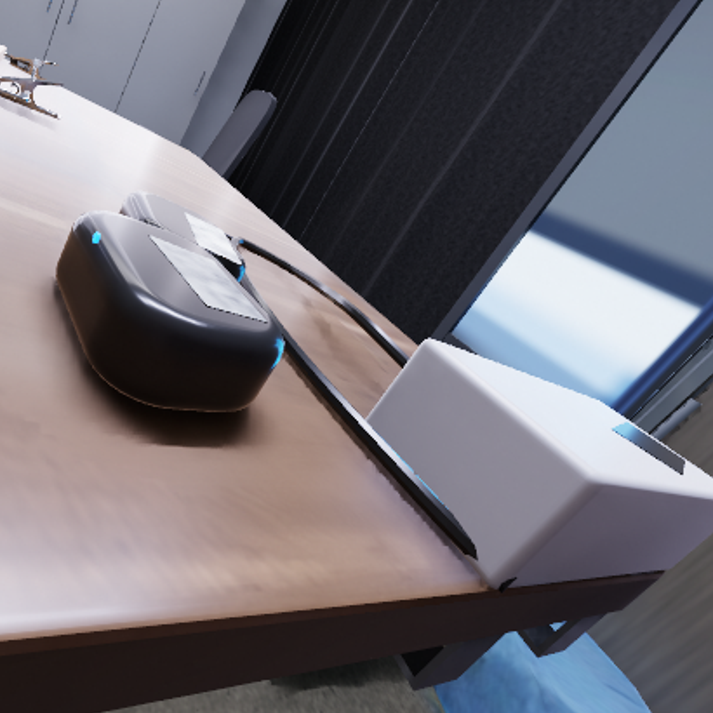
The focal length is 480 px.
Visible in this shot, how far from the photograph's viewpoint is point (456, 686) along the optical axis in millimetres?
1287

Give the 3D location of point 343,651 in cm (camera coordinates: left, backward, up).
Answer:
(0.6, -11.8, -6.5)

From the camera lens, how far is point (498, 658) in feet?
3.973

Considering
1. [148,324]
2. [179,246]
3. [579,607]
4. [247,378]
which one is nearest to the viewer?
[148,324]

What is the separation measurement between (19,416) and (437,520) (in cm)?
11.5

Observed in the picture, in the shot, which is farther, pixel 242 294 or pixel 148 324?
pixel 242 294

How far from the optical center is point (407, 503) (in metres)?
0.157

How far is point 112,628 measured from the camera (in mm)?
67

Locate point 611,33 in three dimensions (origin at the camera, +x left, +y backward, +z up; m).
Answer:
(-0.679, -1.539, 0.938)

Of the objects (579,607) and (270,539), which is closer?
(270,539)

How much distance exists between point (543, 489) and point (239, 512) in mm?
77

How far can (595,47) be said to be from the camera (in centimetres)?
156.0

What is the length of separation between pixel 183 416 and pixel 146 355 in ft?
0.075

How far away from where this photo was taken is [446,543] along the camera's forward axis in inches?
5.96

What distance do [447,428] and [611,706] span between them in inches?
50.29

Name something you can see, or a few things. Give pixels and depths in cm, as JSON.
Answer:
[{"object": "white electronic box", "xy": [560, 470], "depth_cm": 13.8}]

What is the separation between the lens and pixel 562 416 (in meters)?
0.176

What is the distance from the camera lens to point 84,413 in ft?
0.318
